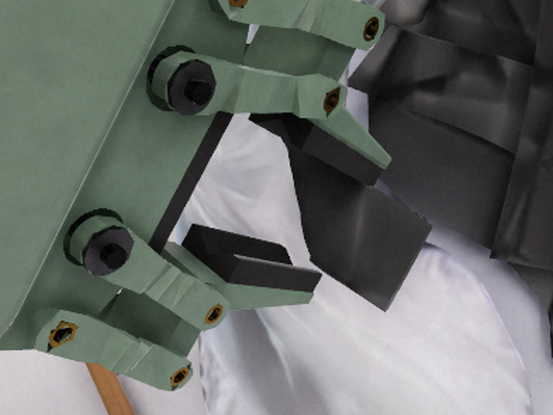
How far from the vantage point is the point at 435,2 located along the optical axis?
253mm

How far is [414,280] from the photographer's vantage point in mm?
190

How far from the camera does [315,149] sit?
15.1 centimetres

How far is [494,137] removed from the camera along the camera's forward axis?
222mm

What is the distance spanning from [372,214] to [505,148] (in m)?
0.075

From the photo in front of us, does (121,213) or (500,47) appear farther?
(500,47)

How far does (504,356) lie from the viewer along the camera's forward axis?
7.44 inches

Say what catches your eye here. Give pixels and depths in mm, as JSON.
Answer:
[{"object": "black rectangular strip", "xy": [332, 206], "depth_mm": 193}]

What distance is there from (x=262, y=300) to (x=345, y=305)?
41 millimetres

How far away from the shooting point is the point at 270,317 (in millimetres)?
224

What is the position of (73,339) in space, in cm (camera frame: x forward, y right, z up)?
(11.1, -4.1, -2.7)

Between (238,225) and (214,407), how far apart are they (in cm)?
8.4

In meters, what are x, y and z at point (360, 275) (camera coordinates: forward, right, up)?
(0.187, 0.029, -0.023)

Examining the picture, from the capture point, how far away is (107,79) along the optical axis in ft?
0.275

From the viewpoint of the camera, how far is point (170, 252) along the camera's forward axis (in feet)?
0.493

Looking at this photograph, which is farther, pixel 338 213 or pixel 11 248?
pixel 338 213

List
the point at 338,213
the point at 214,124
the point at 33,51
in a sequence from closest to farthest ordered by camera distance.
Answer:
the point at 33,51 < the point at 214,124 < the point at 338,213

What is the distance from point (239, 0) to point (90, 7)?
0.032 meters
